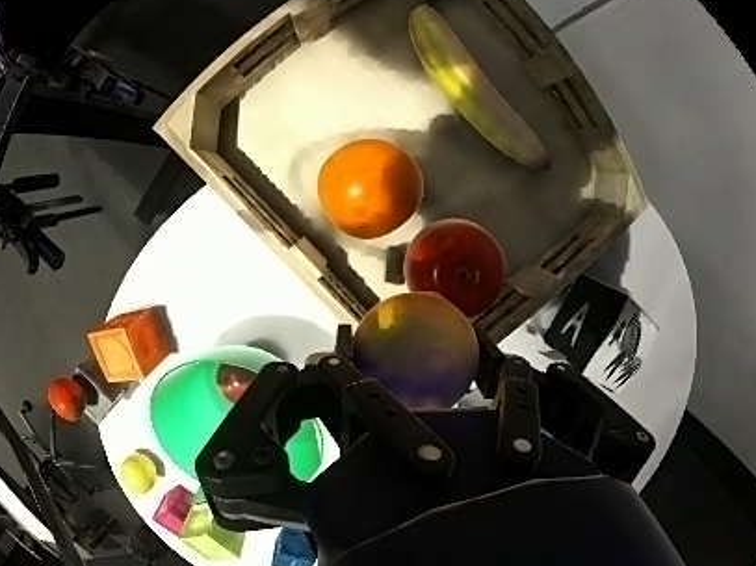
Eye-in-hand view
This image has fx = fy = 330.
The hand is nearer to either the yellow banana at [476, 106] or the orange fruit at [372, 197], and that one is the orange fruit.
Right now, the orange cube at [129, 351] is 0.246m from the gripper tips.
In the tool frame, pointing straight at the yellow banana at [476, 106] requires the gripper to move up.
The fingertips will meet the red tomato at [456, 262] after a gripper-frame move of 0.037m to the right, 0.032m up and 0.045m forward.
